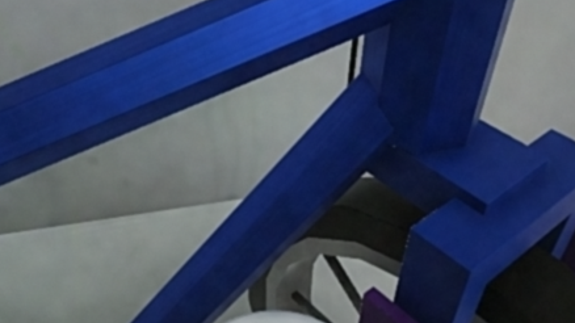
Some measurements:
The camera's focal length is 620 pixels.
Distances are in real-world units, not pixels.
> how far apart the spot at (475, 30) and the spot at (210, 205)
The Euclidean distance from the spot at (475, 30) to the spot at (210, 205) measures 321 mm.
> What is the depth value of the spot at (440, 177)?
The range from the camera to the spot at (440, 177) is 143 mm.
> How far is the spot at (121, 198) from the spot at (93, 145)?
A string stretched from the spot at (121, 198) to the spot at (93, 145) would measure 295 mm.
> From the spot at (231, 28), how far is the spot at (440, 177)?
Going straight from the spot at (231, 28) to the spot at (440, 177) covers 58 mm.
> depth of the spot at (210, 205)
The camera is separated from the spot at (210, 205) by 431 mm.
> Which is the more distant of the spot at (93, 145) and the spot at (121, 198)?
In terms of distance to the camera, between the spot at (93, 145) and the spot at (121, 198) the larger belongs to the spot at (121, 198).
